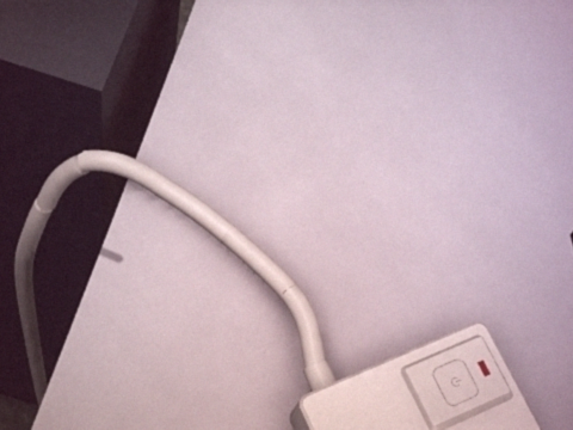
Question: I'm trying to figure out if the spot at (319, 416) or the spot at (423, 90) is closer to the camera. Which? Tell me briefly.
Answer: The spot at (319, 416), by the look of it.

Question: Can you measure the spot at (37, 203) to the white power cord at (146, 177) in cm? Tell me briefly.
Answer: Roughly 6.3 centimetres.

Question: how far between the spot at (217, 16) and the spot at (423, 90)
Report lengths in cm. Tell me briefly.
Answer: My estimate is 10.3 centimetres.

Question: How far away from the viewer does the white power cord at (146, 177) sit in cm? Tell me briefly.
Answer: Estimated at 51.3 centimetres.

Question: At what distance from the camera does the spot at (444, 19) appear in cm? Tell me briefly.
Answer: Roughly 57.8 centimetres from the viewpoint.

Question: What's the 3D distance the spot at (464, 135) to the spot at (284, 146) in cm? Tell me briefly.
Answer: Somewhere around 8.6 centimetres.

Question: At what distance from the camera does the spot at (284, 146) appear in cm? Tell me briefly.
Answer: Looks like 53.9 centimetres.

